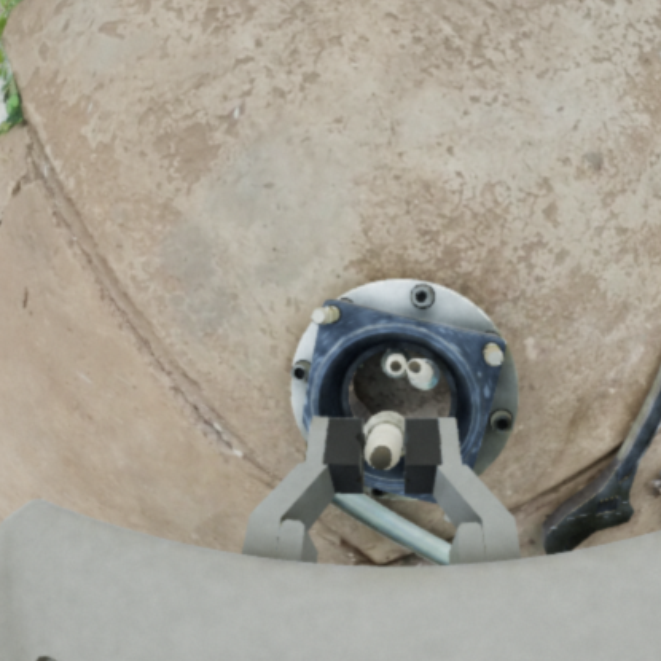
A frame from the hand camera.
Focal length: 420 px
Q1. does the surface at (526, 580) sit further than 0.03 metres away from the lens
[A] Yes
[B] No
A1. A

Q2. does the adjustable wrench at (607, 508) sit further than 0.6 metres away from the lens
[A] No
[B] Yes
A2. A

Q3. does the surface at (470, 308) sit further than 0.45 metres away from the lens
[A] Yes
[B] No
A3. B

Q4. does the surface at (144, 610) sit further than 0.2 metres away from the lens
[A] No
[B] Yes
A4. A

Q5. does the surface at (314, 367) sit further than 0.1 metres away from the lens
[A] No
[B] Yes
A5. B

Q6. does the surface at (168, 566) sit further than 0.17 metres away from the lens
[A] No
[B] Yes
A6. A

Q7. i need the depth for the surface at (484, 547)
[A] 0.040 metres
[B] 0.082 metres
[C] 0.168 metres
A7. B

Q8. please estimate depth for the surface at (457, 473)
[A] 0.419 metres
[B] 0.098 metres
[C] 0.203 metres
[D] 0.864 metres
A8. B

